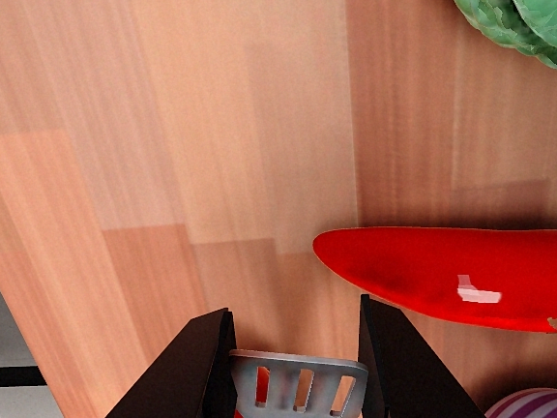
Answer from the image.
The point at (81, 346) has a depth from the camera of 17.6 cm.
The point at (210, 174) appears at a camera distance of 13.9 cm.
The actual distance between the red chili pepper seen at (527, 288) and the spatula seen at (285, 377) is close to 7.1 cm.
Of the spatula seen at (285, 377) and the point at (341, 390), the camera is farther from the point at (341, 390).
